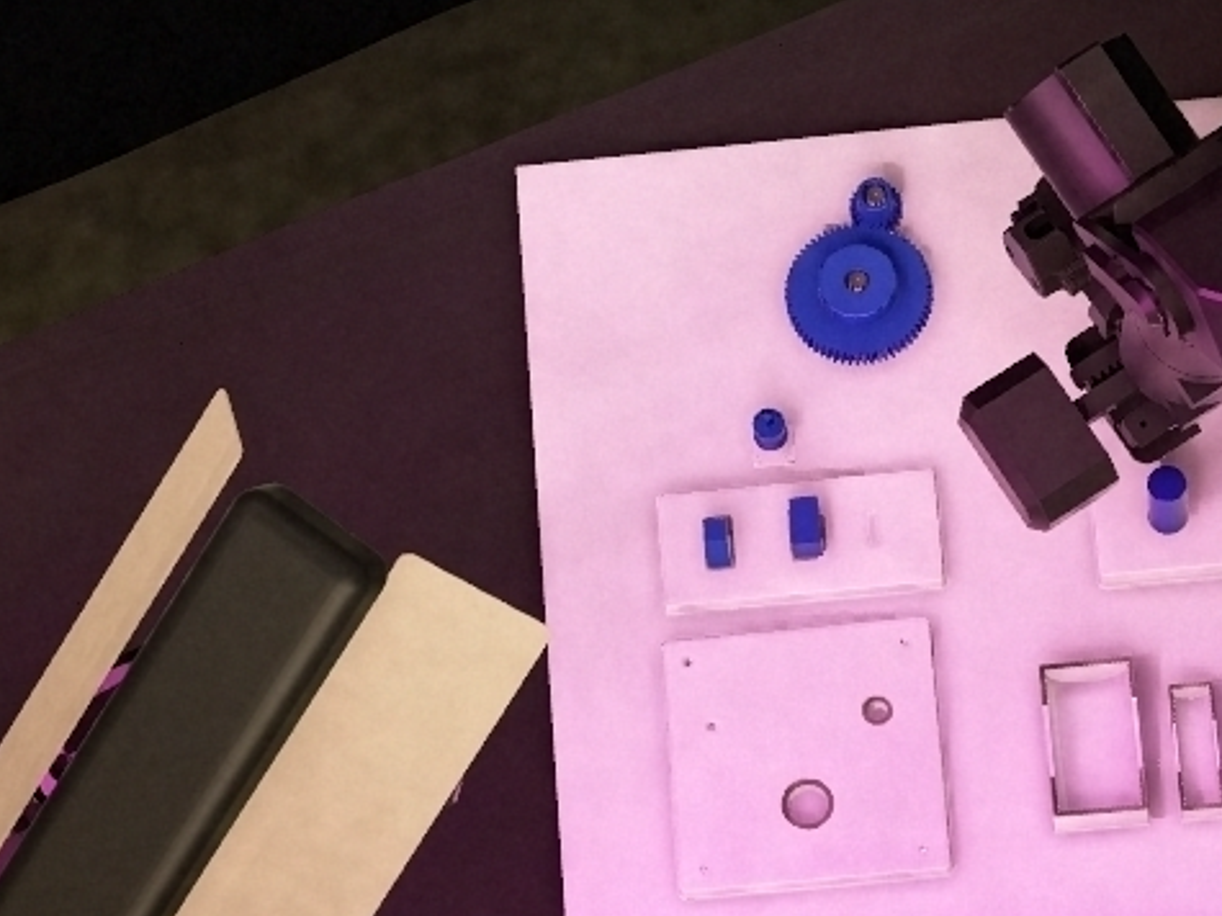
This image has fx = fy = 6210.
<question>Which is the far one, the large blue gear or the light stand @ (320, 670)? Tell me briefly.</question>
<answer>Looks like the large blue gear.</answer>
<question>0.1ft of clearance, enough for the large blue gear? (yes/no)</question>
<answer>no</answer>
